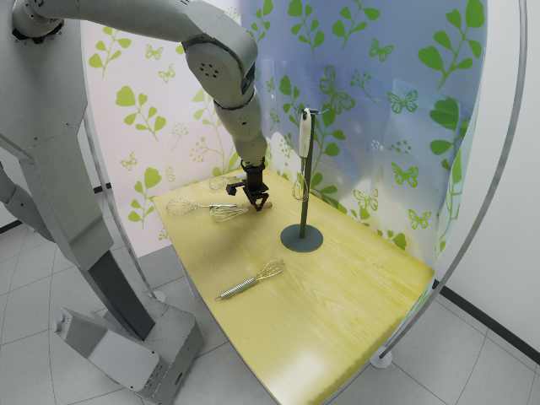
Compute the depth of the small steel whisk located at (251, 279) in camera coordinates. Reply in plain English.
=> Around 59.0 cm.
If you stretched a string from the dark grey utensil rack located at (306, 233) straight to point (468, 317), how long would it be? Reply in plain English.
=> Roughly 146.1 cm in a straight line.
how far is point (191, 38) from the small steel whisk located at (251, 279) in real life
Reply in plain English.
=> Close to 55.2 cm.
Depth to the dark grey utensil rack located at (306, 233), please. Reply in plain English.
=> The dark grey utensil rack located at (306, 233) sits about 77.8 cm away.
